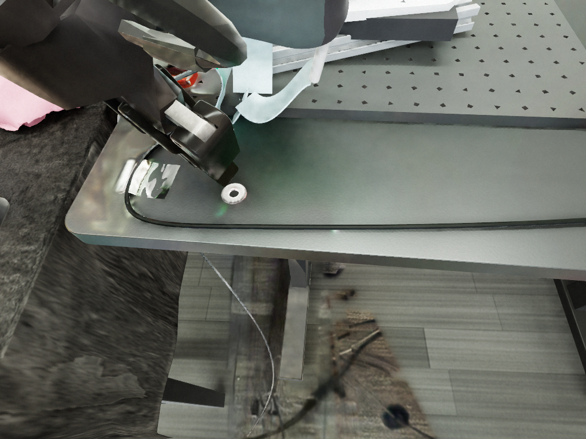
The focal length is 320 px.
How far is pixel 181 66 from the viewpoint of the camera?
83 millimetres

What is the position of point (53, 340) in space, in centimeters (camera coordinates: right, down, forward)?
(-22.0, 11.1, 29.5)

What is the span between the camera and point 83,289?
1.103 ft

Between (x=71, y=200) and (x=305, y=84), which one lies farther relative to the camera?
(x=71, y=200)

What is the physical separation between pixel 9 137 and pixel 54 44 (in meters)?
0.348

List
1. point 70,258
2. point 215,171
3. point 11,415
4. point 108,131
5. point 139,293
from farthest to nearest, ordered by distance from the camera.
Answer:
1. point 139,293
2. point 108,131
3. point 70,258
4. point 11,415
5. point 215,171

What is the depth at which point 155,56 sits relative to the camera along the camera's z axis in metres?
0.088

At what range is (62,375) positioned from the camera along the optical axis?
30.3 cm

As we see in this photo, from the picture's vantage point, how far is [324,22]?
0.671 feet

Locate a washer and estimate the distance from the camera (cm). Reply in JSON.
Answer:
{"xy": [226, 200], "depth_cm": 28.0}

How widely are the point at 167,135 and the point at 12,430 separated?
0.863 ft

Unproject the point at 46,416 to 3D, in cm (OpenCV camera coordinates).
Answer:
(-21.7, 17.4, 28.3)

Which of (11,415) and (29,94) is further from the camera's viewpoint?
(29,94)

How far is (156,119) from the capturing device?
169 millimetres

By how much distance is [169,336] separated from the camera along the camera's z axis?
1.673ft

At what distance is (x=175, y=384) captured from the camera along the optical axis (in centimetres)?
65.1

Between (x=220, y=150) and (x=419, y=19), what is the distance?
0.875 ft

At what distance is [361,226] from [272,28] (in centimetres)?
15.3
